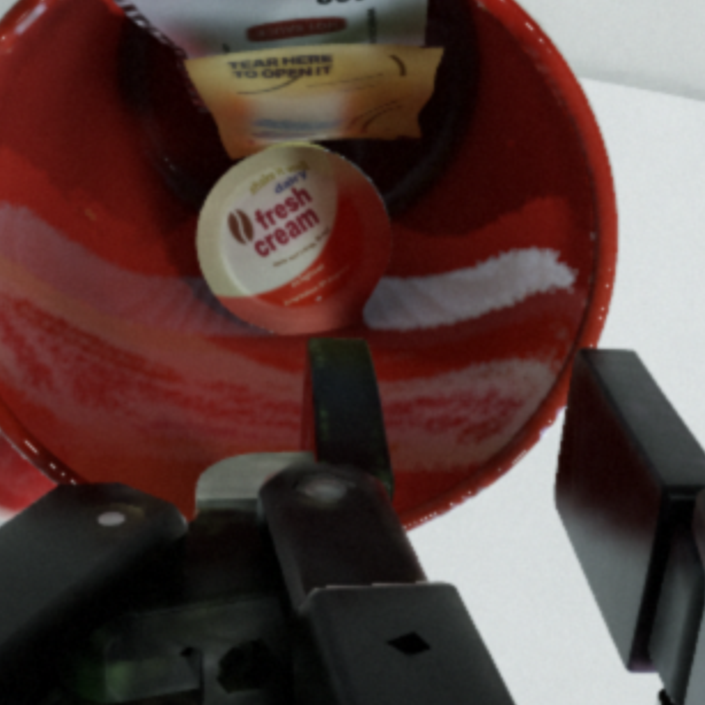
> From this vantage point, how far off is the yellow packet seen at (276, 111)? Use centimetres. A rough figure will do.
23 cm
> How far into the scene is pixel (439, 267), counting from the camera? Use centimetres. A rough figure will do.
25 cm
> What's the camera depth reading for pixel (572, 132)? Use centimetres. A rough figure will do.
18 cm
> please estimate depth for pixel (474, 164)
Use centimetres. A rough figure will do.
26 cm
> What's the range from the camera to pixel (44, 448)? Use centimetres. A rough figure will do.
19 cm
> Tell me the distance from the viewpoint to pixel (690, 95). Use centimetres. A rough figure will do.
29 cm
